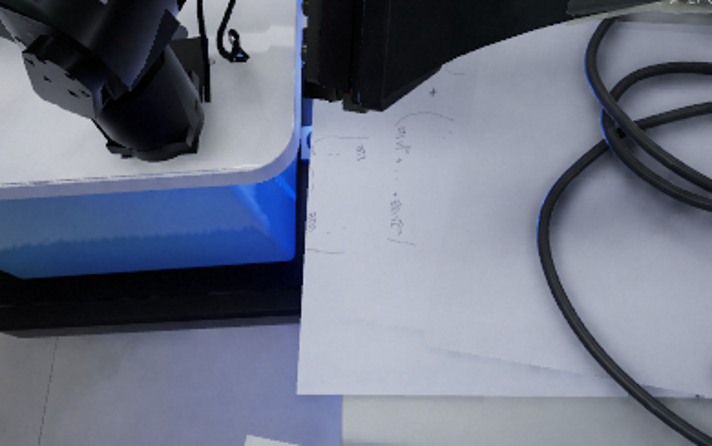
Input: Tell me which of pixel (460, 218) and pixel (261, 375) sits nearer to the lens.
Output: Pixel (460, 218).
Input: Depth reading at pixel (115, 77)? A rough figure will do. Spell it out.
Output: Twelve inches.
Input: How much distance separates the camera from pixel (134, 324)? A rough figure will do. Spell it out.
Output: Forty-two inches.
